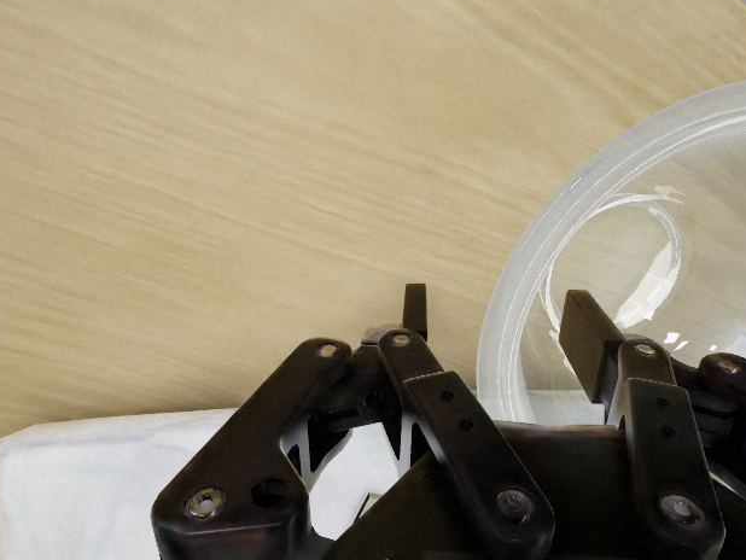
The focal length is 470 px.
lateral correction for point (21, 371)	Left by 20.3 centimeters.
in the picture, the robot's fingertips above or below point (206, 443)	Above.
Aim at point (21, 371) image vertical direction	Down.
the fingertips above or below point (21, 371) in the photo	Above.
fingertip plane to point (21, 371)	2.0 centimeters.
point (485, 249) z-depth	22.2 centimeters.
